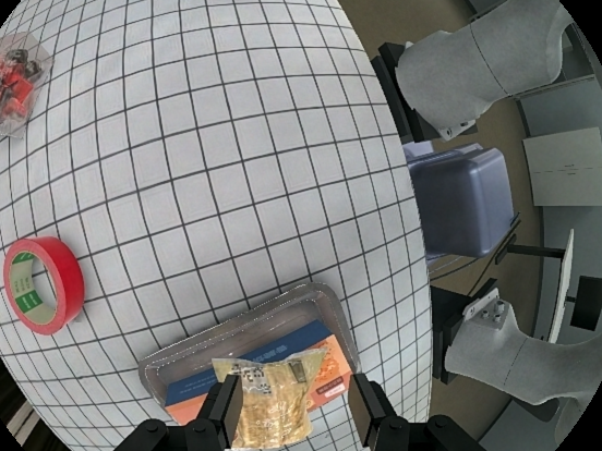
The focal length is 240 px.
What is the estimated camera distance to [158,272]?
0.214m

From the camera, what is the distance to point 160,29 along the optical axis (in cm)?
19.3

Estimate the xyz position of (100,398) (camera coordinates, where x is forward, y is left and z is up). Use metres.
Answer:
(0.178, 0.259, -0.231)

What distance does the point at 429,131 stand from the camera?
0.313 m

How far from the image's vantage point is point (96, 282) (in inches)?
7.37

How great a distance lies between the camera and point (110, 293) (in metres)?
0.194

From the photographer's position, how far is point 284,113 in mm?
255

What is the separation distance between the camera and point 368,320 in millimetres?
306

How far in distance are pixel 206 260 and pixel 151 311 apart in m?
0.086

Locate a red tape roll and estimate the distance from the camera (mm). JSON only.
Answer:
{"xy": [43, 316], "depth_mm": 139}

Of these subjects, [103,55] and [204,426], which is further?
[103,55]

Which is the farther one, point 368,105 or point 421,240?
point 421,240

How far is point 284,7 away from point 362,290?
0.417 meters

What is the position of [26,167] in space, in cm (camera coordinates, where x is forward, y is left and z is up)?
(14.3, 32.4, 6.9)

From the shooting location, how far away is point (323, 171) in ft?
0.898

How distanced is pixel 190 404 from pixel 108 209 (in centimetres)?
22.0

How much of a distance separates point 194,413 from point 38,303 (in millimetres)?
223

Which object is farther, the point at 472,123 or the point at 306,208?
the point at 472,123
